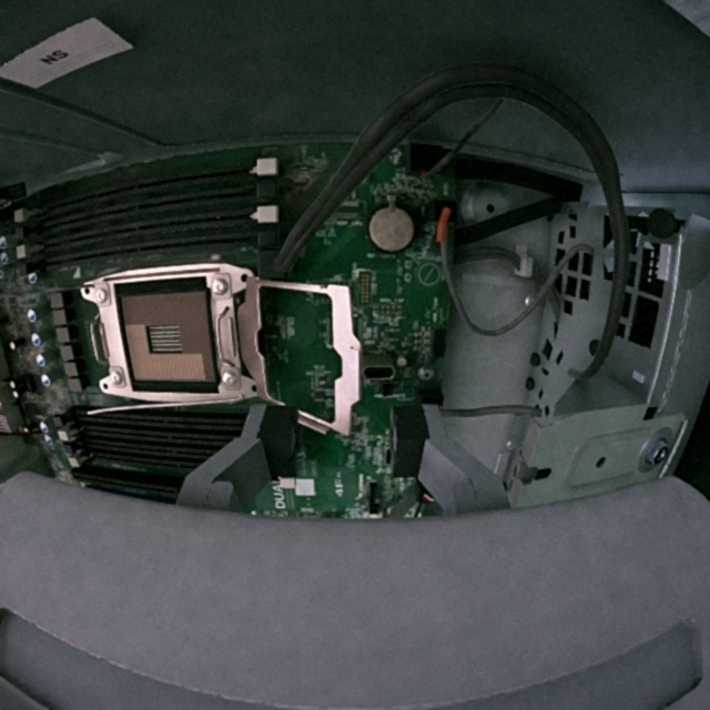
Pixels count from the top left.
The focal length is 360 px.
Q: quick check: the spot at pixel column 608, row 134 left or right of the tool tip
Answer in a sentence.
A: Relative to the gripper, the spot at pixel column 608, row 134 is on the right.
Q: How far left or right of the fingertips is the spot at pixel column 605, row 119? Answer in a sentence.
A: Lining my fingers up with the spot at pixel column 605, row 119 takes a sideways move of 80 mm right.
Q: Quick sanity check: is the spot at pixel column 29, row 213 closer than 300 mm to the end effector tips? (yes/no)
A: Yes
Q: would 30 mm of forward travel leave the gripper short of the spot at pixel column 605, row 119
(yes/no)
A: No
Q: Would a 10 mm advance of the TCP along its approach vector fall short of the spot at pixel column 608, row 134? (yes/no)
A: Yes
